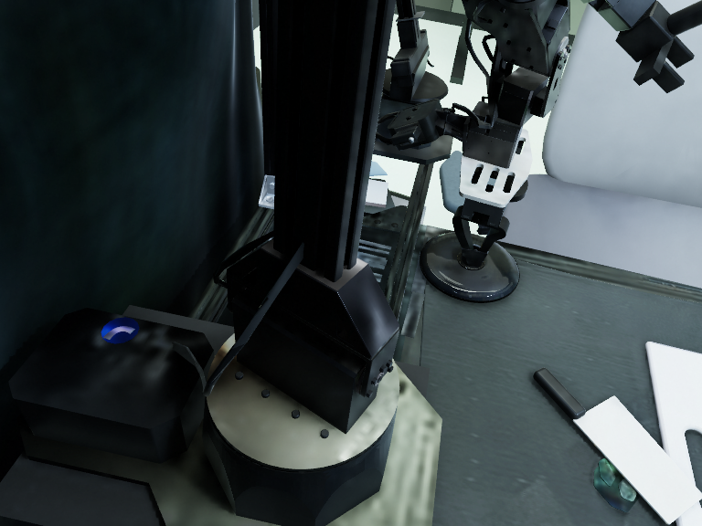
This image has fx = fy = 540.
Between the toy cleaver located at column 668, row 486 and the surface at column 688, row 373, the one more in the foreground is the toy cleaver located at column 668, row 486.
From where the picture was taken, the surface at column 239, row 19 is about 536 mm away.
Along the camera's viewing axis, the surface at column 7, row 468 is 438 mm out.
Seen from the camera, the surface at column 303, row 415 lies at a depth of 334 mm.
